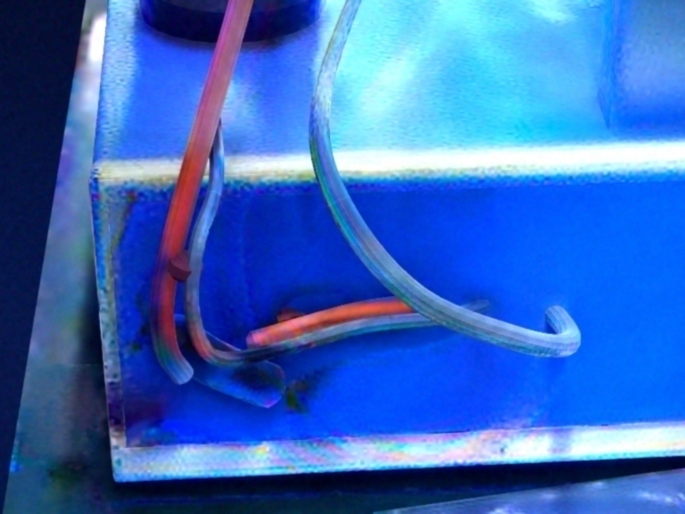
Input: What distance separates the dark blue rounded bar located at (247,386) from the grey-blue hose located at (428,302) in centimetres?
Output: 9.7
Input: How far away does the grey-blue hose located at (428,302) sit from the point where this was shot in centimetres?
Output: 50.7
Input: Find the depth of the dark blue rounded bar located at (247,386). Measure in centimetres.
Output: 58.4
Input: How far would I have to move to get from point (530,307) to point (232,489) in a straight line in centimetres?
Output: 12.1
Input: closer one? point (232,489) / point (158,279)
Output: point (158,279)
